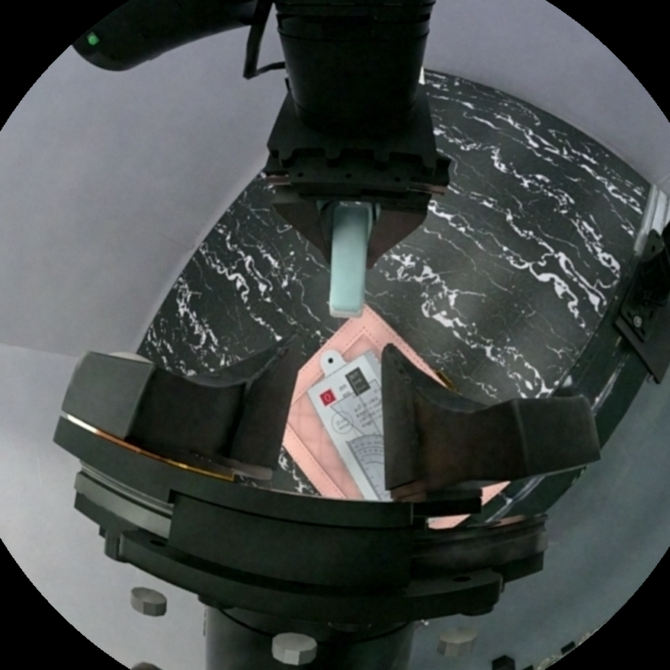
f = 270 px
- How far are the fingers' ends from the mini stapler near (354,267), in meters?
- 0.042 m.
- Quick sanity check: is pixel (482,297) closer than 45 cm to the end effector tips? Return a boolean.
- True
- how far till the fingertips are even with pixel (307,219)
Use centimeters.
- 4.0 cm.
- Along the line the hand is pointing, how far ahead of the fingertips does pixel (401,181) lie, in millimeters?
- 28 mm.
